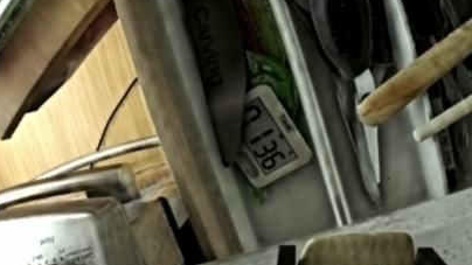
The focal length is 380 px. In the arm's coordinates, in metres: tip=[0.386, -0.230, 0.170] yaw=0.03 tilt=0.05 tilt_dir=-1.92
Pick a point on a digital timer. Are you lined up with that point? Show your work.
Digital timer: at (265, 120)
Where the gripper would land: (330, 179)
Gap right in the picture ≈ -0.056 m
Gap up in the picture ≈ 0.044 m
Picture right, in the arm's axes = (cos(yaw), sin(yaw)) = (cos(0.03), sin(0.03)) = (1.000, 0.030)
Picture up, in the arm's axes = (-sin(yaw), cos(yaw)) = (-0.030, 1.000)
Move = gap right × picture right + gap up × picture up = -0.056 × (1.000, 0.030) + 0.044 × (-0.030, 1.000) = (-0.057, 0.042) m
Goal = tip + move = (0.386, -0.230) + (-0.057, 0.042) = (0.329, -0.188) m
Length of the move = √((-0.057)² + 0.042²) = 0.071 m
Lined up (within 0.02 m)? 0.071 ≥ 0.02, so no
